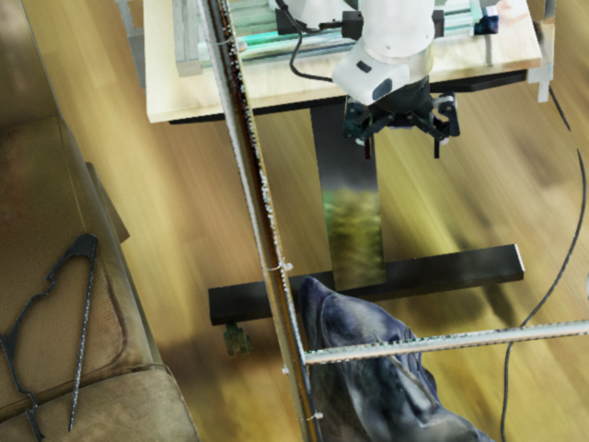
[request] What's the z-distance of the spot at pixel (300, 34) from the camera?
[reply] 1.76 m
[request] How much depth separates the black clothes hanger at (90, 240) from the spot at pixel (457, 233)?
[reply] 0.52 m
[request] Estimate depth: the metal clothing rack at (234, 104).
[reply] 1.12 m
[request] Where along the depth axis is the spot at pixel (524, 212), counting from the camera?
[reply] 2.68 m
[request] Which one is closer up, the spot at pixel (25, 88) or the spot at pixel (198, 187)?
[reply] the spot at pixel (25, 88)
